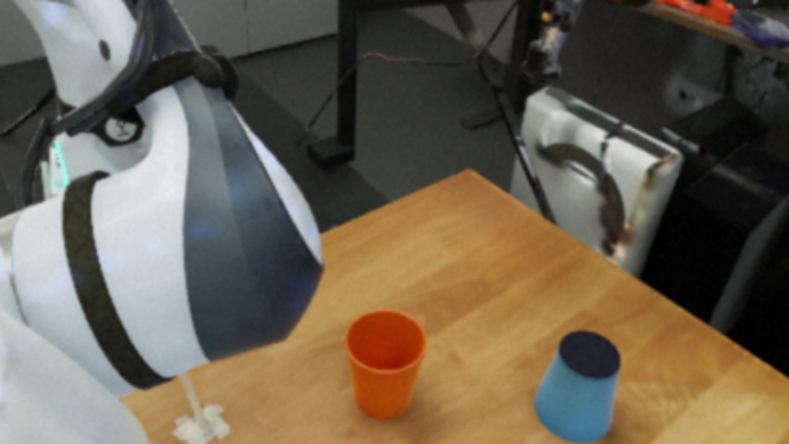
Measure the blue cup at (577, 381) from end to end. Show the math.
True span ≈ 10.6 cm
Opposite edges: (568, 440), (585, 330)
Span in pixels = √((585 − 568)² + (440 − 330)²) = 111 px
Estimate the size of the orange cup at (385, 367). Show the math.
True span ≈ 10.4 cm
Opposite edges: (385, 309), (385, 419)
Span in pixels = 419 − 309 = 110 px
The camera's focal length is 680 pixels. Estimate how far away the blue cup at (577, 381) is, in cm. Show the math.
Depth = focal length × true span ÷ span in pixels = 680 × 10.6 ÷ 111 = 64.9 cm
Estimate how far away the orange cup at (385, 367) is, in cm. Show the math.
Depth = focal length × true span ÷ span in pixels = 680 × 10.4 ÷ 110 = 64.3 cm
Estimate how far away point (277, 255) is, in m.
0.28
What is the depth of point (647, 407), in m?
0.70
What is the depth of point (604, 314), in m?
0.80
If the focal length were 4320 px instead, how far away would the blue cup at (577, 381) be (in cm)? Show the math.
Depth = focal length × true span ÷ span in pixels = 4320 × 10.6 ÷ 111 = 412.5 cm
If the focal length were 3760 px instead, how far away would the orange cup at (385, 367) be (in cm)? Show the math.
Depth = focal length × true span ÷ span in pixels = 3760 × 10.4 ÷ 110 = 355.5 cm
